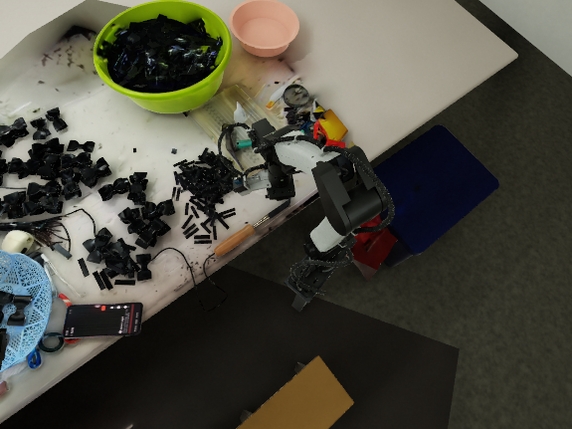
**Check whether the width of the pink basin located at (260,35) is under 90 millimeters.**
No.

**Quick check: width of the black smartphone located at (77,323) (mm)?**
74

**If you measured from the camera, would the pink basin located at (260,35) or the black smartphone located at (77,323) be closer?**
black smartphone

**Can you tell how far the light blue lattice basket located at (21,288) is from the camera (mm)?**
891

